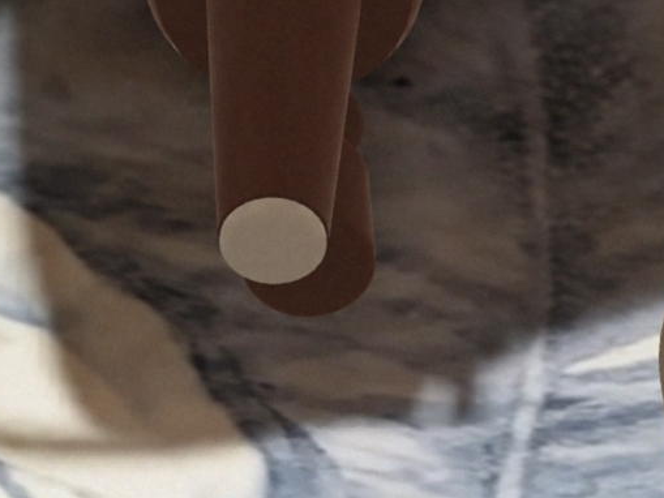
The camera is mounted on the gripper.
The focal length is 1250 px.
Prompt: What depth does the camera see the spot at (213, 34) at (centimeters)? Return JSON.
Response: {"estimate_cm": 11.8}

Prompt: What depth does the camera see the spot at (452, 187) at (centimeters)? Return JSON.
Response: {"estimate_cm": 17.0}

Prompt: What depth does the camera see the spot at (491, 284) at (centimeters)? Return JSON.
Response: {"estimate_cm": 18.3}

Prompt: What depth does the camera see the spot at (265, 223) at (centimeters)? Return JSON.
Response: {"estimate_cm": 9.8}

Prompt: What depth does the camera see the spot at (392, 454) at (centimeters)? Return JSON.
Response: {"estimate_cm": 21.0}

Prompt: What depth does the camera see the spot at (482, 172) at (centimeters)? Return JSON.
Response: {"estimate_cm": 16.8}

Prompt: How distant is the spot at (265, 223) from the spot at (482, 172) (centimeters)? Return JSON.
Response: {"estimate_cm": 7.5}

